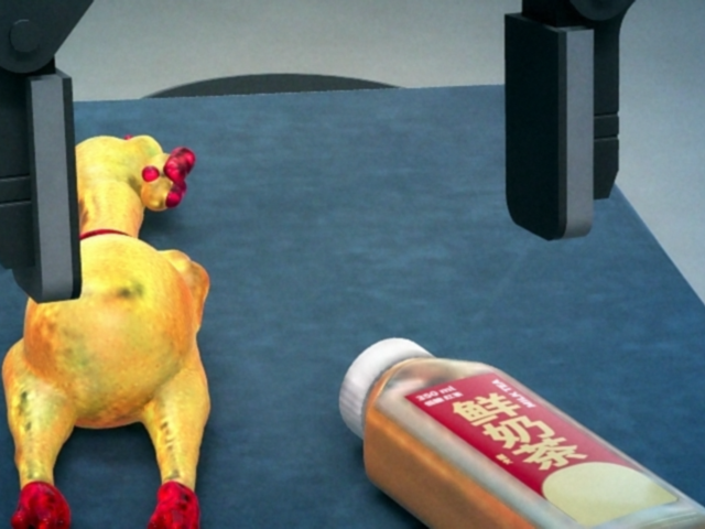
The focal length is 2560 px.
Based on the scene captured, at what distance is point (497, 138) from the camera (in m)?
1.269

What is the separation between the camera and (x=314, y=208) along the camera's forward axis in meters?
1.179

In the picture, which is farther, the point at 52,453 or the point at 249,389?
the point at 249,389

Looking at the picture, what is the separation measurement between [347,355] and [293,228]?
13.0 cm

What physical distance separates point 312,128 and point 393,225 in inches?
4.90

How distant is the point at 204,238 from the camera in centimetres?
114.4

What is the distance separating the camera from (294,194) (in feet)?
3.917

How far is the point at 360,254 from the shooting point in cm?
113.4

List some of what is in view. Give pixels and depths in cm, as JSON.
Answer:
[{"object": "yellow rubber chicken", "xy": [112, 354], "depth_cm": 94.6}]

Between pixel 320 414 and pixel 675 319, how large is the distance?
0.588 ft

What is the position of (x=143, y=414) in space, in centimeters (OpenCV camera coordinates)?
(-7.9, 5.7, 96.2)

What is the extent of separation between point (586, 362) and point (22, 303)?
0.238m

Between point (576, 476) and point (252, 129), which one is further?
point (252, 129)

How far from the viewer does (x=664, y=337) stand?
106.8cm

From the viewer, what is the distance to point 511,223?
1.172m

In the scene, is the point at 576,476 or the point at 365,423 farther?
the point at 365,423

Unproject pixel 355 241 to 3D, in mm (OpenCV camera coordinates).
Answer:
(1, -10, 1146)

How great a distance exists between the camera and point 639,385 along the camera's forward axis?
1.027 m
